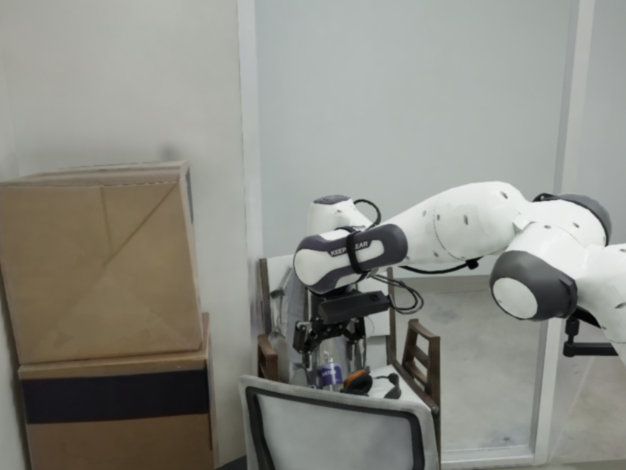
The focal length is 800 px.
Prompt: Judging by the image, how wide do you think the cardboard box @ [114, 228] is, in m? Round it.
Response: 0.5 m

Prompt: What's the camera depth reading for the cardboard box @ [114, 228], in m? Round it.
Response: 2.2 m

